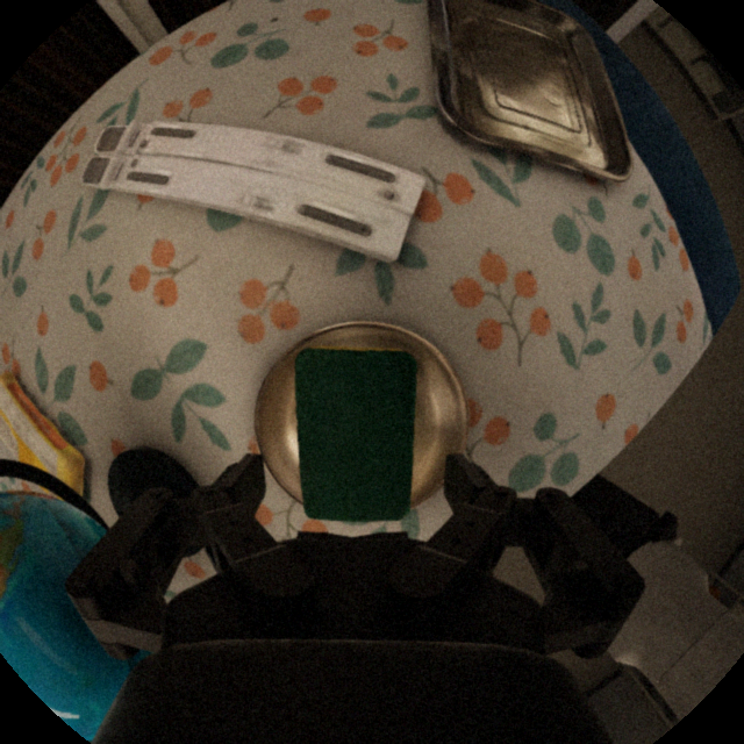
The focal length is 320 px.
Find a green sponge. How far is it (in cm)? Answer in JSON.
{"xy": [348, 480], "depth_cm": 18.2}
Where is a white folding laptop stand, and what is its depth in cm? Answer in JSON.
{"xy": [230, 176], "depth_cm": 16.6}
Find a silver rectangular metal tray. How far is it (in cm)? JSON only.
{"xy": [543, 66], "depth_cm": 17.2}
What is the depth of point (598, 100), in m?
0.174
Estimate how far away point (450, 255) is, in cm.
19.9
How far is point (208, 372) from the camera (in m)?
0.201
